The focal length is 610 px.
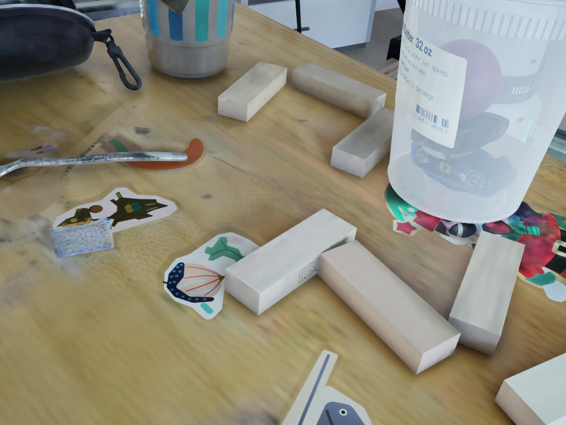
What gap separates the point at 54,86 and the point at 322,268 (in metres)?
0.28

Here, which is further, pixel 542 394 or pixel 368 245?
pixel 368 245

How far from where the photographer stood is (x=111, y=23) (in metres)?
0.58

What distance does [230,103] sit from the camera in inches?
17.58

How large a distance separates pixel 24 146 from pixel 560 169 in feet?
1.20

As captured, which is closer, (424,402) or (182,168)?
(424,402)

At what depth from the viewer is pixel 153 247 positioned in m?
0.33

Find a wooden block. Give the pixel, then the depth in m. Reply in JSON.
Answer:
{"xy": [269, 269], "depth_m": 0.302}

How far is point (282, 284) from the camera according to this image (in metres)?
0.30

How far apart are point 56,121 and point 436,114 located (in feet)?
0.86

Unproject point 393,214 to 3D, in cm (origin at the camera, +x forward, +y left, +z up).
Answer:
(37.2, -6.7, -0.2)

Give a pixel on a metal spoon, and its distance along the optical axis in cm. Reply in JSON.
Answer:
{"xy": [94, 159], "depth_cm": 37.9}

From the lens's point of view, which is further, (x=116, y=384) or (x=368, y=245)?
(x=368, y=245)

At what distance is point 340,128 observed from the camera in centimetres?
45.4

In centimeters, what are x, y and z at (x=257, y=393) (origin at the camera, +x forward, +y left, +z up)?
(26.1, 1.1, -7.7)

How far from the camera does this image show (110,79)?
1.604ft

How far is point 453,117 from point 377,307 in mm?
113

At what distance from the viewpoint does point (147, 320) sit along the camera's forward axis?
0.29 meters

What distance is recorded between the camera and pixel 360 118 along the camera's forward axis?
0.47m
